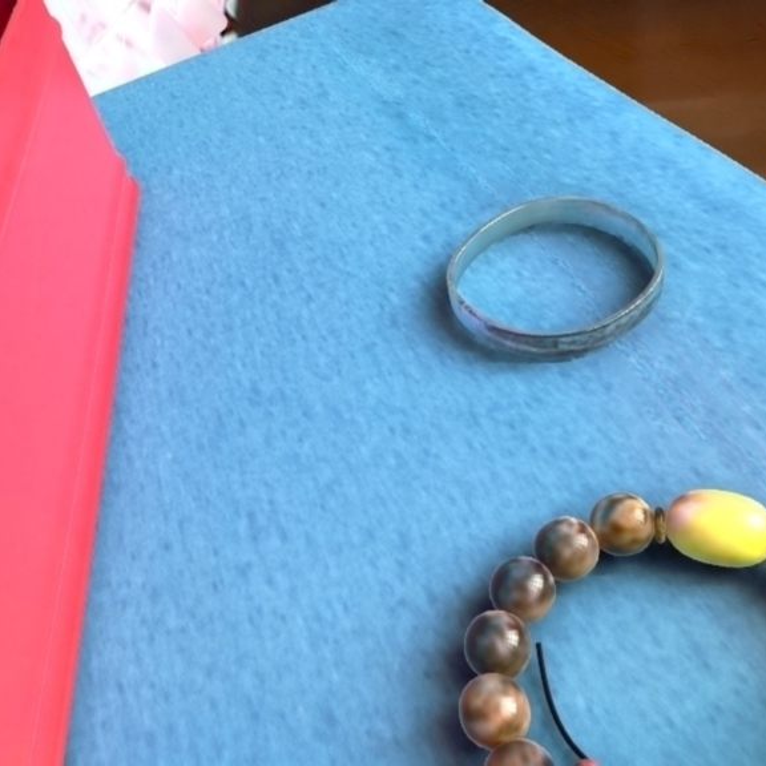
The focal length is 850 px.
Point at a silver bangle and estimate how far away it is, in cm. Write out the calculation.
Position in the image: (494, 333)
Endpoints: (447, 276), (663, 276)
Size in the image = 663 − 447 = 216 px
Real size ≈ 5.0 cm
Distance from the camera = focal length × real size / size in the image = 850 × 5.0 / 216 = 19.7 cm
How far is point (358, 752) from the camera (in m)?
0.138
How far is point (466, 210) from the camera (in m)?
0.235
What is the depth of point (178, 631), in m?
0.162
